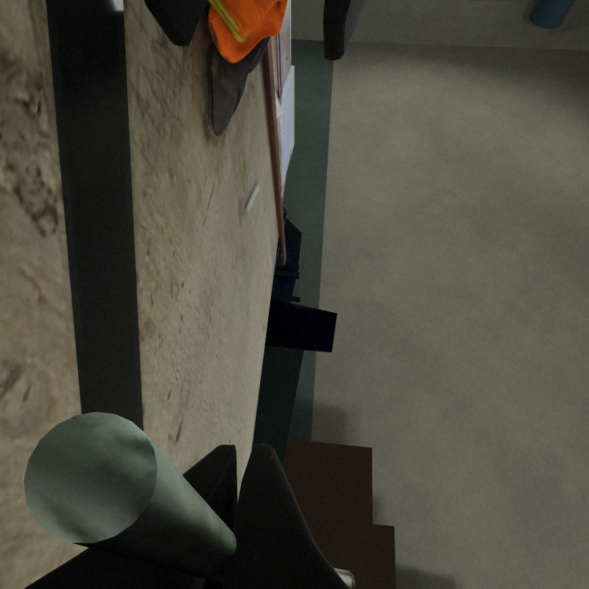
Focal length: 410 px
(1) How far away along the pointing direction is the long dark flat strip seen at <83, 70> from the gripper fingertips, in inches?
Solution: 6 in
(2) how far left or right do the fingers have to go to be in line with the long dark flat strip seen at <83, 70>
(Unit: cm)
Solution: 10 cm to the left
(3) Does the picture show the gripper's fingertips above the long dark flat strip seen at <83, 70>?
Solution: no
